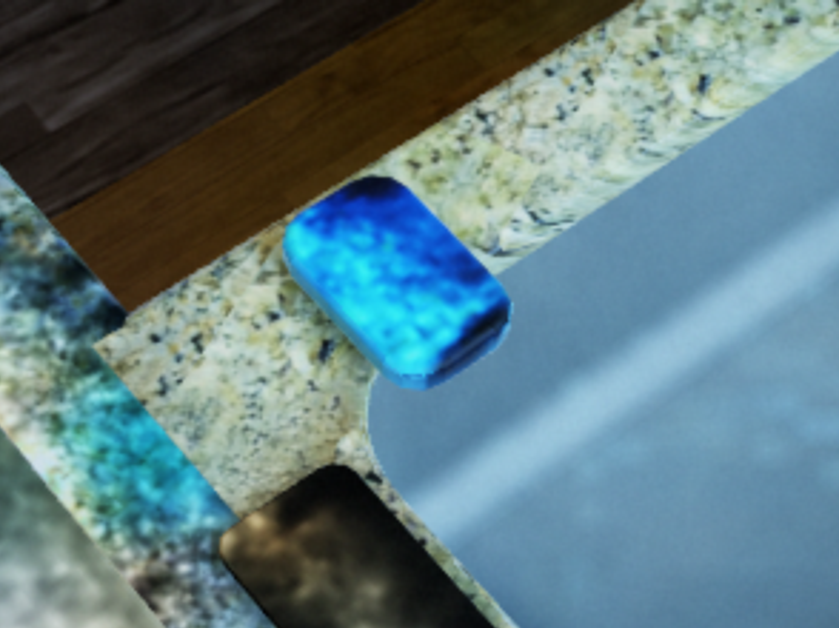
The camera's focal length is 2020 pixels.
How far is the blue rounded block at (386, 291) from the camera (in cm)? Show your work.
Real span ≈ 8.7 cm
Edge pixels: (342, 333), (450, 231)
Apparent span = √((450 - 342)² + (333 - 231)²) = 149 px
Distance from the camera = focal length × real span / apparent span = 2020 × 8.7 / 149 = 117.9 cm
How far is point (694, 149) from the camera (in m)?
1.309
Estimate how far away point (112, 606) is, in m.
0.991
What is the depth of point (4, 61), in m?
2.350
